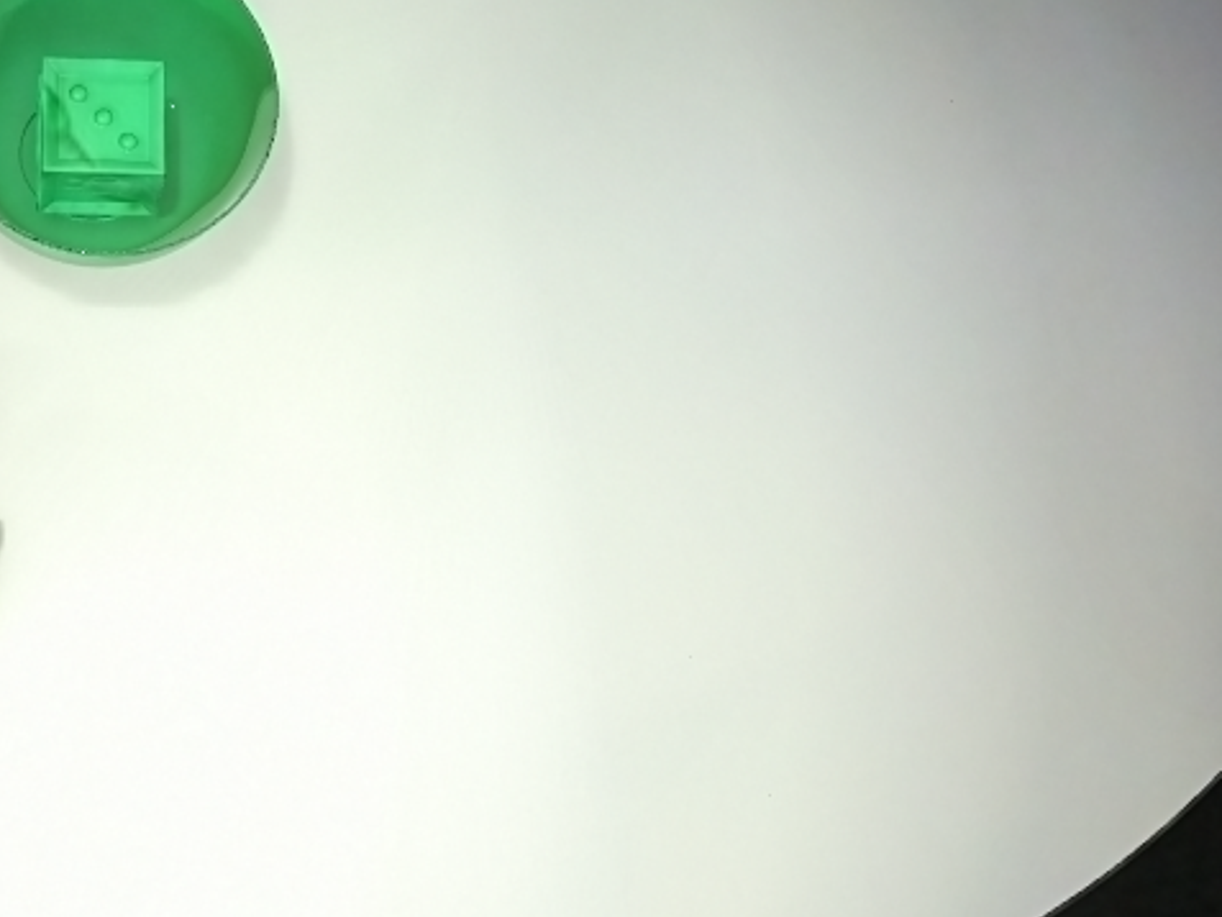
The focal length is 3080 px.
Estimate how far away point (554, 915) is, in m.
1.34
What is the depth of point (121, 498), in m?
1.35
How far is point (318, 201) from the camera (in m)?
1.41
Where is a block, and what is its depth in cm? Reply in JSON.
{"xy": [124, 121], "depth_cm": 134.5}
